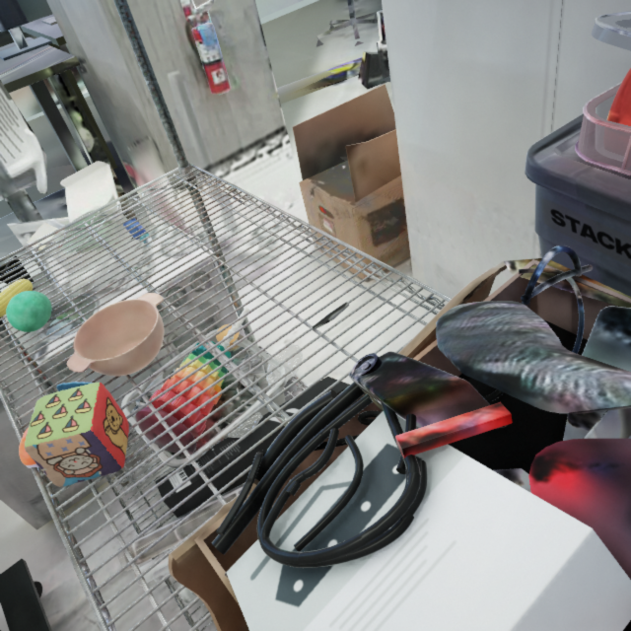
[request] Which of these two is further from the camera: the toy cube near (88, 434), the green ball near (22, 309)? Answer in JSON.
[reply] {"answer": "green ball"}
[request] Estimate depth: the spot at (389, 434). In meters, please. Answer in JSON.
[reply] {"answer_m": 0.298}
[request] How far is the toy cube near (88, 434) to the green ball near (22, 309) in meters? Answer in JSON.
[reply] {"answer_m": 0.350}
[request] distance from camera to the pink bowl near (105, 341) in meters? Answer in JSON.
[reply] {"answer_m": 0.785}
